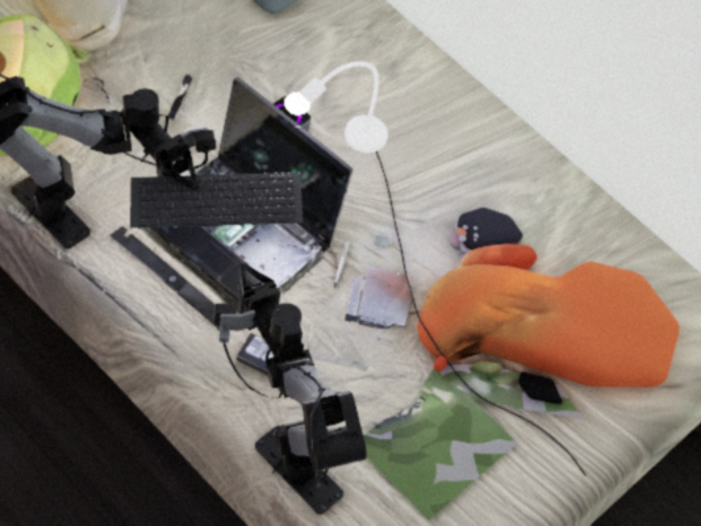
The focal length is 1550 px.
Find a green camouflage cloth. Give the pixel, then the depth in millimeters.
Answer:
[449, 460], 3143 millimeters

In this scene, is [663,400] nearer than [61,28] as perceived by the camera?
Yes

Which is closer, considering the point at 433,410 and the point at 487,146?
the point at 433,410

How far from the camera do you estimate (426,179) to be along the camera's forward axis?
3.527 meters

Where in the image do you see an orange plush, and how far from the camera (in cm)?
(626, 335), 326.6 cm

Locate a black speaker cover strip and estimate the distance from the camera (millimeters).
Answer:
(174, 282), 3293 millimeters

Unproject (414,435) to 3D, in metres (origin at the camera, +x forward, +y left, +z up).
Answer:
(3.165, -0.131, -0.353)

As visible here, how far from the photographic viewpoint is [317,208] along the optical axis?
3331 mm

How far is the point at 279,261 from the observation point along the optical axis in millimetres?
3343

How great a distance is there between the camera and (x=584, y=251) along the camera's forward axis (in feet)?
11.395

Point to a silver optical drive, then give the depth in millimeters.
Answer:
(387, 300), 3332 millimeters

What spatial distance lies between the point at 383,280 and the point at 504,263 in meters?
0.264

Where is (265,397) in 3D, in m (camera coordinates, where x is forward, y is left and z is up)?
(3.177, 0.175, -0.276)

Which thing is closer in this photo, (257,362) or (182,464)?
(257,362)

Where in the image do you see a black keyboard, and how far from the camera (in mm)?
[176,211], 3074 mm

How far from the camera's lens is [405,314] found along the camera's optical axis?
3320mm

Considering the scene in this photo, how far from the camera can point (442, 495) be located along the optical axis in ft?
10.183

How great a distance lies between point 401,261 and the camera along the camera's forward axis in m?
3.399

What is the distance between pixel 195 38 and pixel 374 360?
94.0cm

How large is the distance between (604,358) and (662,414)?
183mm

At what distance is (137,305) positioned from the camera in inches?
128.11

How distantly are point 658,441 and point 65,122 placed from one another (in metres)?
1.389
